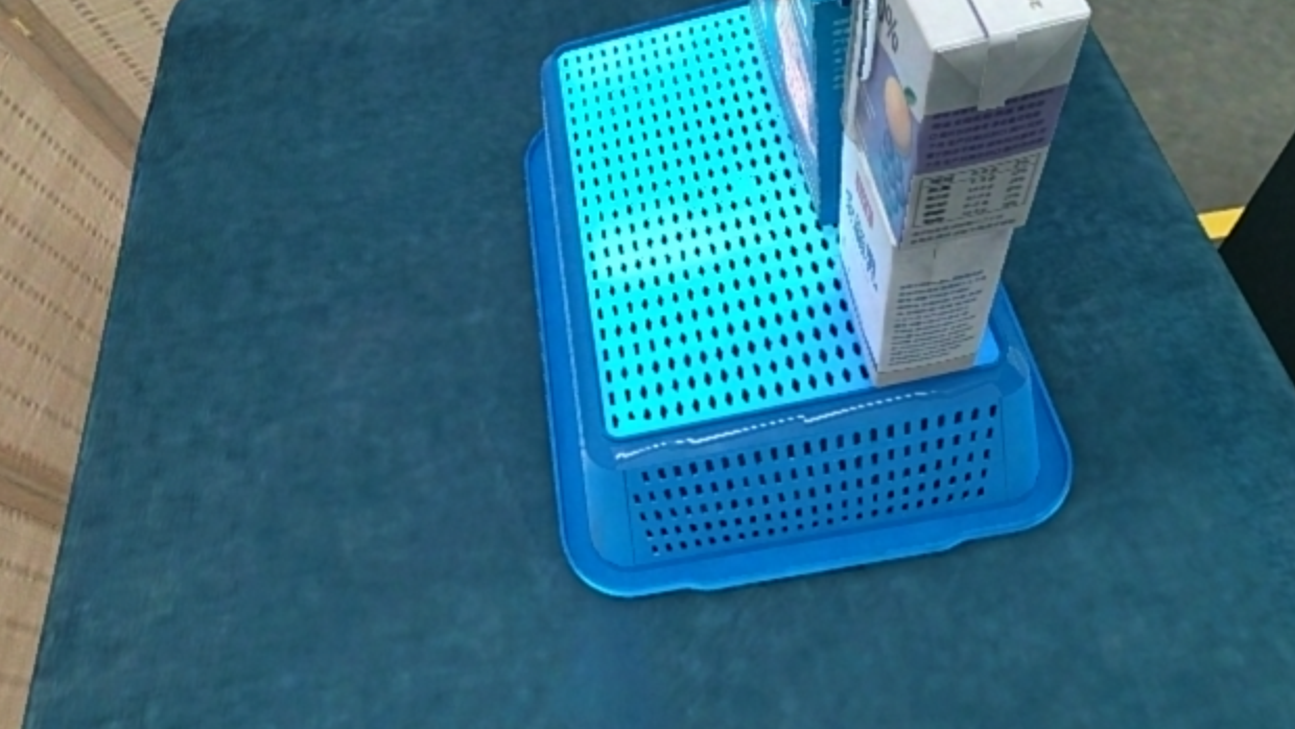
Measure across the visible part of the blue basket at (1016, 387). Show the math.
Actual span ≈ 32.5 cm
Edge pixels: (732, 0), (828, 569)
Span in pixels = √((828 − 732)² + (569 − 0)²) = 577 px
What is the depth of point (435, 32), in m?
0.726
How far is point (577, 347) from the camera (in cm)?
43.7
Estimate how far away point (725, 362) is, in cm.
41.1
